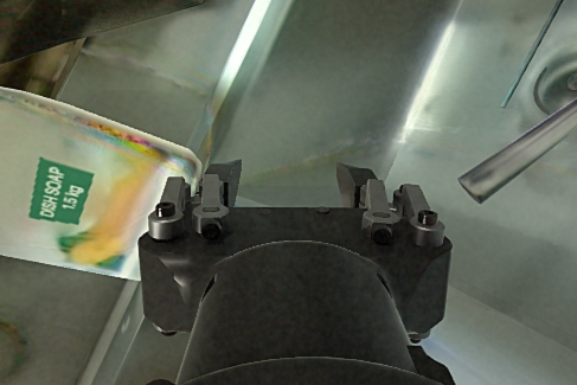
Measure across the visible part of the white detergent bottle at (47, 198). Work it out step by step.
Real size ≈ 15.0 cm
Opposite edges: (25, 259), (80, 109)
Size in pixels = sqrt((80 - 25)^2 + (259 - 109)^2) = 160 px
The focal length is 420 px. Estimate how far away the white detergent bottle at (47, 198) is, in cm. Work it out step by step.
Distance = focal length * real size / size in pixels = 420 * 15.0 / 160 = 39.4 cm
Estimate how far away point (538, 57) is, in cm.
44.1
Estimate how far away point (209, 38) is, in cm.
51.0
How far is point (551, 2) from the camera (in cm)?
45.5
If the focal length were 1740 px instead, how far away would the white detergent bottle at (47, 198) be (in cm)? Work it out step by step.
Distance = focal length * real size / size in pixels = 1740 * 15.0 / 160 = 163.1 cm
